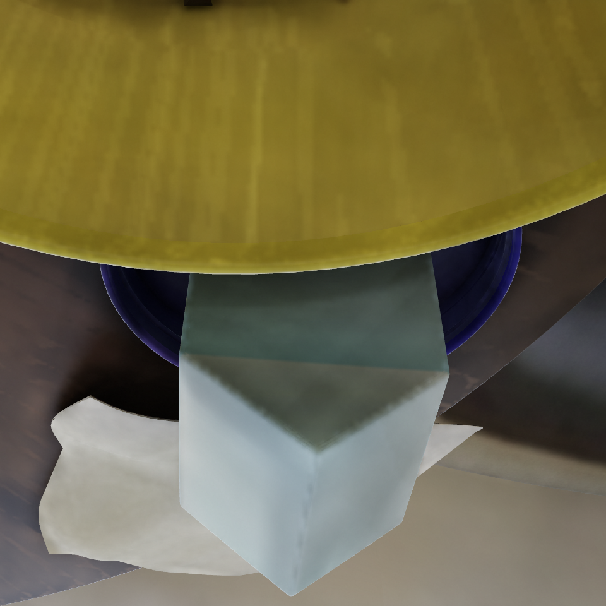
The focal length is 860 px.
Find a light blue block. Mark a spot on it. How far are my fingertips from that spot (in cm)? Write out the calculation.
Where the fingertips would meet: pixel (304, 470), depth ≈ 8.1 cm
Light blue block: pixel (319, 368), depth ≈ 14.9 cm
Ahead = object depth - fingertip depth = 14.9 - 8.1 = 6.8 cm
Right of the fingertips ≈ 0.5 cm
Down from the fingertips ≈ -0.5 cm
Distance = sqrt(ahead^2 + right^2 + down^2) = sqrt(6.8^2 + 0.5^2 + (-0.5)^2) = 6.8 cm
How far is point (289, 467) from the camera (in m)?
0.14
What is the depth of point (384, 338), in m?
0.15
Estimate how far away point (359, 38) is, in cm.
13.0
